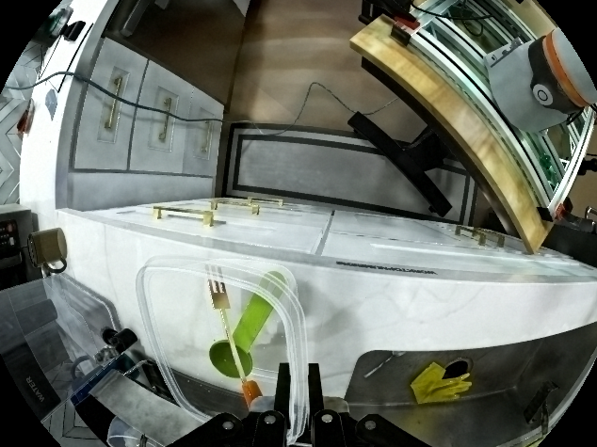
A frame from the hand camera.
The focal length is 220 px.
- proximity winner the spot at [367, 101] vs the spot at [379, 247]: spot at [379, 247]
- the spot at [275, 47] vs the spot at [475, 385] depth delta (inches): 24.7
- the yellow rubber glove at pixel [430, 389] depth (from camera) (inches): 16.6
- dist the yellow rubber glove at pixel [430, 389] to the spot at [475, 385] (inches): 7.1
